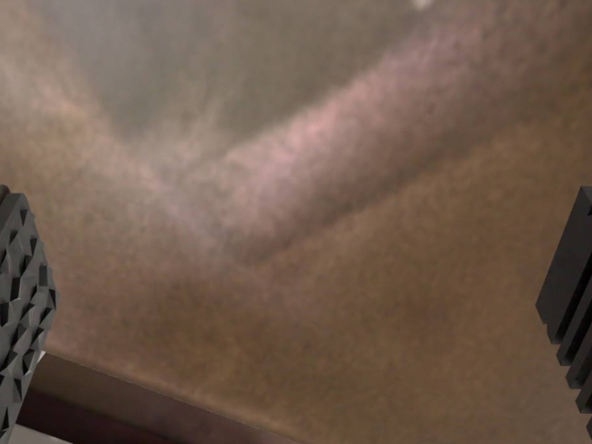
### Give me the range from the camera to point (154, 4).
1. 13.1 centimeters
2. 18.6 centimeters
2. 18.6 centimeters

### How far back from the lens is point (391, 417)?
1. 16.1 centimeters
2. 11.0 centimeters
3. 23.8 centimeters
3. 23.8 centimeters

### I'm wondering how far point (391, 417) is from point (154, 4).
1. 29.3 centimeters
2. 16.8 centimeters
2. 16.8 centimeters

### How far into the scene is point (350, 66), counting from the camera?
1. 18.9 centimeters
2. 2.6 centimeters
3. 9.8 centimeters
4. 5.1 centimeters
1. 18.9 centimeters

